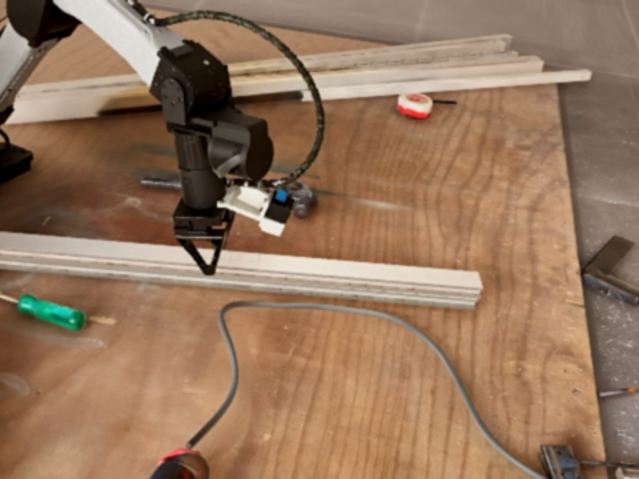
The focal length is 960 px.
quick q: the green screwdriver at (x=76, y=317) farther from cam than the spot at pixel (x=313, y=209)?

No.

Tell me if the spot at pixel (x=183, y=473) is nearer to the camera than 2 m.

Yes.

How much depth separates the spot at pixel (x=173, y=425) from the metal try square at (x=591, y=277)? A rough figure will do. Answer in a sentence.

Relative to the camera, the metal try square at (x=591, y=277) is deeper than the spot at pixel (x=173, y=425) by 0.4 m.

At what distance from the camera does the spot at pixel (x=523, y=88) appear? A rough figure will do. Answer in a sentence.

Looking through the camera, the spot at pixel (x=523, y=88) is about 2.1 m away.

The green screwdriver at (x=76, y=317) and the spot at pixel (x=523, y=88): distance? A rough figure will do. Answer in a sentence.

The green screwdriver at (x=76, y=317) and the spot at pixel (x=523, y=88) are 1.3 m apart.

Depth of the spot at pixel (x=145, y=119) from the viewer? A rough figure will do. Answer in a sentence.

The picture puts the spot at pixel (x=145, y=119) at a depth of 1.8 m.

